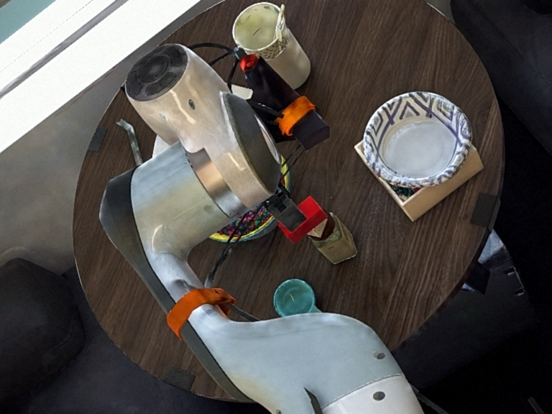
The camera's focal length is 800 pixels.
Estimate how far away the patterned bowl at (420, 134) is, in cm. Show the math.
Physical size ≈ 15.2 cm
Opposite edges: (363, 140), (472, 140)
Apparent size = 472 − 363 = 109 px
Distance from the camera = focal length × physical size ÷ apparent size = 800 × 15.2 ÷ 109 = 111.6 cm
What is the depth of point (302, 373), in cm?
64.1
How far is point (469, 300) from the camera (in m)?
1.689
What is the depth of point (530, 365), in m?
2.038
